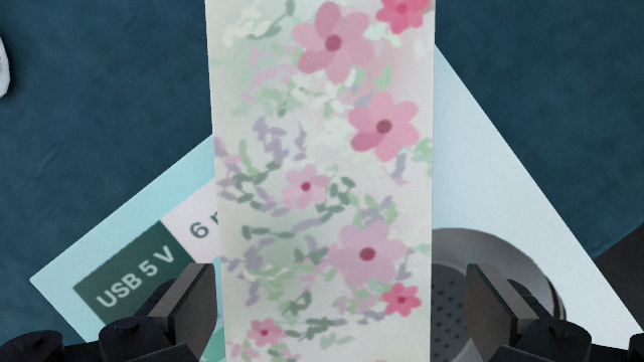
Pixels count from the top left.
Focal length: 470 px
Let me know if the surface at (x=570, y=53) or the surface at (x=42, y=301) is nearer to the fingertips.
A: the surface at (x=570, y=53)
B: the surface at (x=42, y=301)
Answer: A
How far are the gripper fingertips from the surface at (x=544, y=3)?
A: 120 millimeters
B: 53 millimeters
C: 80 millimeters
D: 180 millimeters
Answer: D
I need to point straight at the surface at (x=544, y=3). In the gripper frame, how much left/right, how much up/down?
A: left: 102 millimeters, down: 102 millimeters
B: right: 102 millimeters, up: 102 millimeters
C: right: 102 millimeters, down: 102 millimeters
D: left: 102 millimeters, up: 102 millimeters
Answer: B
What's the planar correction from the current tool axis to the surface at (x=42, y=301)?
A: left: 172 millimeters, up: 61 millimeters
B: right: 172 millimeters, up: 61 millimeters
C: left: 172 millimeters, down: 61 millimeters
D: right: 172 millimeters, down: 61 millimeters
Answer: C
